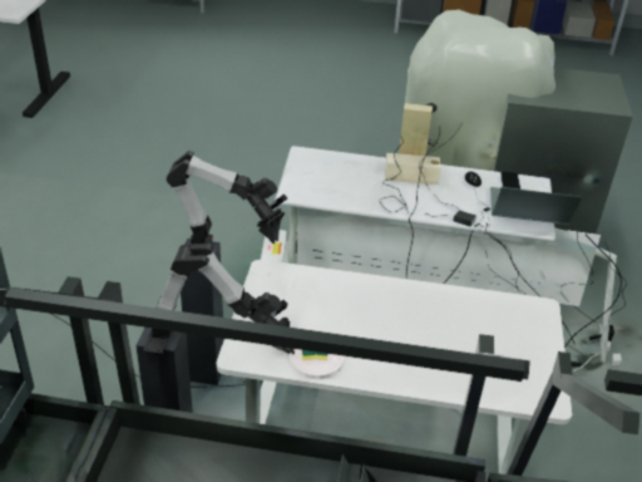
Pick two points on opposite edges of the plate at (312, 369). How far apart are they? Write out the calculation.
Physical span ≈ 16.9 cm
Edges: (291, 360), (339, 367)
Apparent span = sqrt((339 - 291)^2 + (367 - 360)^2) = 49 px
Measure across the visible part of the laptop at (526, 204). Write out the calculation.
Physical span ≈ 37.6 cm
Edges: (490, 200), (575, 210)
Apparent span = sqrt((575 - 490)^2 + (210 - 200)^2) = 86 px
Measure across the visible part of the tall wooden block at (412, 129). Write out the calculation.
Physical span ≈ 12.5 cm
Edges: (401, 128), (428, 131)
Apparent span = sqrt((428 - 401)^2 + (131 - 128)^2) = 27 px
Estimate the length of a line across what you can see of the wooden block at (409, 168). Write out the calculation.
Physical span ≈ 24.8 cm
Edges: (385, 166), (440, 171)
Apparent span = sqrt((440 - 385)^2 + (171 - 166)^2) = 55 px
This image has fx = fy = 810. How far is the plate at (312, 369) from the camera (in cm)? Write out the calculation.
Distance from the camera = focal length * physical span / apparent span = 810 * 16.9 / 49 = 279.4 cm
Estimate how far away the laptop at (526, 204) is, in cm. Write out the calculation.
Distance from the camera = focal length * physical span / apparent span = 810 * 37.6 / 86 = 354.1 cm
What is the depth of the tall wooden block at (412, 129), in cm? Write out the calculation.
Distance from the camera = focal length * physical span / apparent span = 810 * 12.5 / 27 = 375.0 cm
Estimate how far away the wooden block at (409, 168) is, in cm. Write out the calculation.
Distance from the camera = focal length * physical span / apparent span = 810 * 24.8 / 55 = 365.2 cm
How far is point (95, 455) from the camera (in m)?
2.458
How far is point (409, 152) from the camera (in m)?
3.752
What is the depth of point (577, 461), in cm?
345.9
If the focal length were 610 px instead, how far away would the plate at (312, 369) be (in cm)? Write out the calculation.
Distance from the camera = focal length * physical span / apparent span = 610 * 16.9 / 49 = 210.4 cm
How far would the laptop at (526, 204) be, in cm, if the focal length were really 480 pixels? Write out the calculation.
Distance from the camera = focal length * physical span / apparent span = 480 * 37.6 / 86 = 209.9 cm
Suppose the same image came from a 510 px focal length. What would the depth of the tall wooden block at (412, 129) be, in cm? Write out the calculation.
Distance from the camera = focal length * physical span / apparent span = 510 * 12.5 / 27 = 236.1 cm
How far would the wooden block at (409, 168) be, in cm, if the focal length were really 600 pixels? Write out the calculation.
Distance from the camera = focal length * physical span / apparent span = 600 * 24.8 / 55 = 270.5 cm
